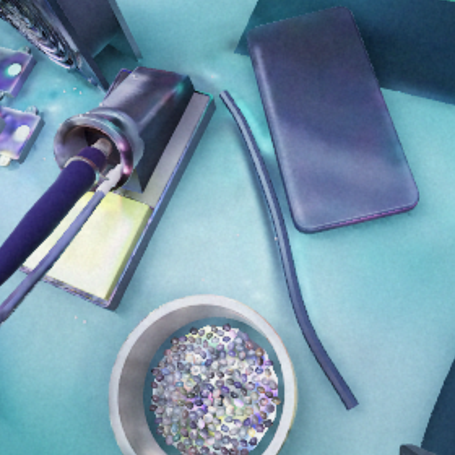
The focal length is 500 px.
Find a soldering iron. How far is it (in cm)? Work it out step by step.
Pixel: (10, 254)
Opposite edges: (19, 221), (63, 254)
Size in the image = √((63 − 19)² + (254 − 221)²) = 55 px
Real size ≈ 2.3 cm
Distance from the camera = focal length × real size ÷ size in the image = 500 × 2.3 ÷ 55 = 20.9 cm
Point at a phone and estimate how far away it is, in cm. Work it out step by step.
Pixel: (309, 70)
Opposite edges: (270, 135), (386, 105)
Size in the image = √((386 − 270)² + (135 − 105)²) = 120 px
Real size ≈ 7.5 cm
Distance from the camera = focal length × real size ÷ size in the image = 500 × 7.5 ÷ 120 = 31.2 cm
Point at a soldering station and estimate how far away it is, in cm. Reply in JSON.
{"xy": [151, 114], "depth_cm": 29.3}
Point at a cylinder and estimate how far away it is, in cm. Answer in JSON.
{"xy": [125, 403], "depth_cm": 24.9}
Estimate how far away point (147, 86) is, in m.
0.31
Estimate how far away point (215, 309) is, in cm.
26.4
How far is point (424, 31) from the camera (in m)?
0.34
